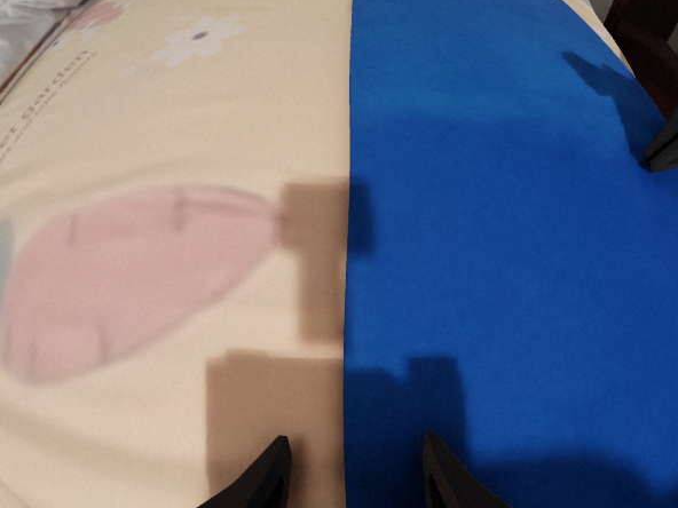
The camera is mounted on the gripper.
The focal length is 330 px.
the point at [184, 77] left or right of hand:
left
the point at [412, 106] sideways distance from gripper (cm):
right: 3
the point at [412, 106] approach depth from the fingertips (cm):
13
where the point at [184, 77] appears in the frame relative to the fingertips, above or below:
above
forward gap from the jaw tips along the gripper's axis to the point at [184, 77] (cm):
18
